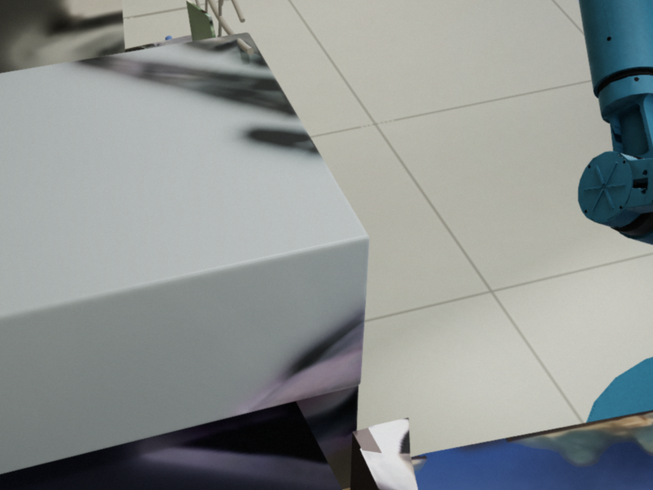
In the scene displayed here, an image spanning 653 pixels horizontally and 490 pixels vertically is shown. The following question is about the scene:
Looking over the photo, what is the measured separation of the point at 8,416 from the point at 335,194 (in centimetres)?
38.7

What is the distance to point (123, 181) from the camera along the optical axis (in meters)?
1.75

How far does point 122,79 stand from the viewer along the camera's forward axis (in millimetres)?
1913

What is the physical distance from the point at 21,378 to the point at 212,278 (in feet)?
0.65

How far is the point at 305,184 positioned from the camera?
176.7 centimetres

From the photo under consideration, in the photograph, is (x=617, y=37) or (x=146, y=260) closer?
(x=146, y=260)

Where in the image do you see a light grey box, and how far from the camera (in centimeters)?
(128, 204), 172.3 centimeters

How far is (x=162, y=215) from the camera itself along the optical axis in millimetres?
1711

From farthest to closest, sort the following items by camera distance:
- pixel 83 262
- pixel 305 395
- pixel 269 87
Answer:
pixel 269 87 > pixel 305 395 > pixel 83 262

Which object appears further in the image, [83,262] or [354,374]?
[354,374]

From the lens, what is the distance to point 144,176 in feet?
5.79

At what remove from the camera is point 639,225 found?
1.77 metres

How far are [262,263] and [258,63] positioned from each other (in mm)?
365

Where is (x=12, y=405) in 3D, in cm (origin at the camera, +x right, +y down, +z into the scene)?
(-29.2, 14.9, 163.8)

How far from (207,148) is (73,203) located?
165 mm

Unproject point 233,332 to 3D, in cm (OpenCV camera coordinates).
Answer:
(-8.9, 8.4, 169.8)

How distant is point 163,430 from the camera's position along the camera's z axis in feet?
5.70

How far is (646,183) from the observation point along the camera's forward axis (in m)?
1.75
